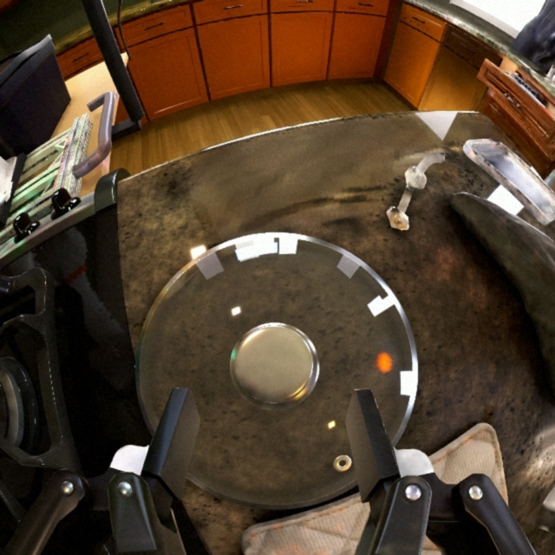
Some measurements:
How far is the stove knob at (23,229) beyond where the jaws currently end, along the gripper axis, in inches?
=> 6.6 in.
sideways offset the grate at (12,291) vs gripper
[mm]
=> Left 240 mm.
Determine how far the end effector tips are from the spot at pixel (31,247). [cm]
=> 30.7 cm.
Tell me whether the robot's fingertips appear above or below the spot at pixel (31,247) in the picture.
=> Below.
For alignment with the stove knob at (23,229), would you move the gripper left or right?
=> Left.
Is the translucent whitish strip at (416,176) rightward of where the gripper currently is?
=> Yes.
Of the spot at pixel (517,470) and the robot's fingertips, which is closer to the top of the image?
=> The robot's fingertips.
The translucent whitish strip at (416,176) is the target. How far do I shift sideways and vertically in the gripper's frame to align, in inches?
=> Right 4.9 in, up 3.2 in.
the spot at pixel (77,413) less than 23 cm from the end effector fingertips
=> Yes.
